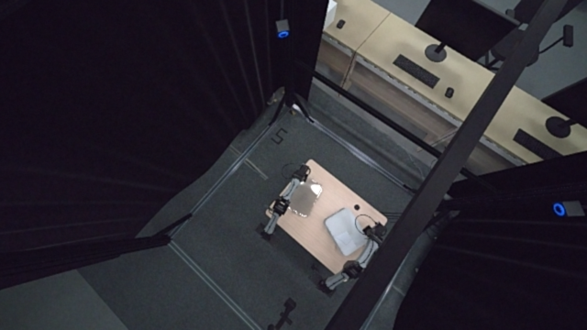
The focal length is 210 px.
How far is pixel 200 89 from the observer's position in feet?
4.742

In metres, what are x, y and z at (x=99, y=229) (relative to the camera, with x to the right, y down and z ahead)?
(-1.552, 0.517, 1.652)

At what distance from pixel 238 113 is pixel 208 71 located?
666mm

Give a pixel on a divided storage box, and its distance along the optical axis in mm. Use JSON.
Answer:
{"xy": [345, 217], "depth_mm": 1588}

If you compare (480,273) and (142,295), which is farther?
(142,295)

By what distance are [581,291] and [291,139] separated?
7.323 ft

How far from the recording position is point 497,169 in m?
1.961

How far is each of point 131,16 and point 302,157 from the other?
5.991ft

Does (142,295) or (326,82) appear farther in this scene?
(142,295)

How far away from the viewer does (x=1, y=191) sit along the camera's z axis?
897 mm

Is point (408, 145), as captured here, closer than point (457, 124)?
No

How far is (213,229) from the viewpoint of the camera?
7.214 feet

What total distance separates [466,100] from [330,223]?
1.594 meters

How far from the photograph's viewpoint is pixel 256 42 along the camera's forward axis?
1.675 meters

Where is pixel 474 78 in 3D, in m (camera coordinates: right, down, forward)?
(1.625, -0.777, 1.852)

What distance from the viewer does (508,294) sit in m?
1.225

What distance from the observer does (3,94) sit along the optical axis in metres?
0.688

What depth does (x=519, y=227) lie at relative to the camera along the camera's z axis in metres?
1.476
